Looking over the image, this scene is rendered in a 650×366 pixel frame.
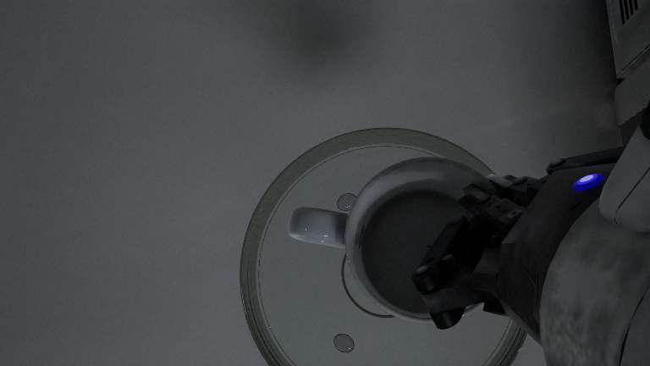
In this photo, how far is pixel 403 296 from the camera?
44.8 centimetres

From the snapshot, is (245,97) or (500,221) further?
(245,97)

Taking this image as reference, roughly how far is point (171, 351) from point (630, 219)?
1.773 feet

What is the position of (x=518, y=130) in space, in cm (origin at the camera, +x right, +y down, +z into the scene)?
(18.3, -5.0, 65.2)

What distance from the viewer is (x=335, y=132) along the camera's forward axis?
26.20 inches

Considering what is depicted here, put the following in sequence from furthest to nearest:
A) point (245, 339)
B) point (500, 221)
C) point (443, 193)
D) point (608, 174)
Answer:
1. point (245, 339)
2. point (443, 193)
3. point (500, 221)
4. point (608, 174)

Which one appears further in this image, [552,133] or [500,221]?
[552,133]

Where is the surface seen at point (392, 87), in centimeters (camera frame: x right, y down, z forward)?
(6.5, -9.2, 66.8)

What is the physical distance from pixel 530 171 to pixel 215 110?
308 mm

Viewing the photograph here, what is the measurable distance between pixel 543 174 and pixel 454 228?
35.1cm

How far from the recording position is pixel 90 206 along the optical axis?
2.207 ft

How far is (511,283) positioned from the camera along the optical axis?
0.803 feet

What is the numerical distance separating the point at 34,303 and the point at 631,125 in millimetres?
573

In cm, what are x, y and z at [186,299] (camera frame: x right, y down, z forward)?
(-13.1, 11.0, 65.1)

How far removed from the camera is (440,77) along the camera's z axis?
66.6 centimetres

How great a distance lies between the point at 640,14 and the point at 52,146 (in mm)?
551

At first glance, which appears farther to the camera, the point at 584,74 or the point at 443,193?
the point at 584,74

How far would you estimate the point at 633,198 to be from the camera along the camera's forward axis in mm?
176

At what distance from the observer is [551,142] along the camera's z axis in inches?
25.51

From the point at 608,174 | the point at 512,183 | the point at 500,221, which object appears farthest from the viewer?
the point at 512,183

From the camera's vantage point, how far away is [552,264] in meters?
0.20

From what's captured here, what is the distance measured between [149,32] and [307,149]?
203 millimetres

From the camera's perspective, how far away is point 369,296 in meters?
0.36
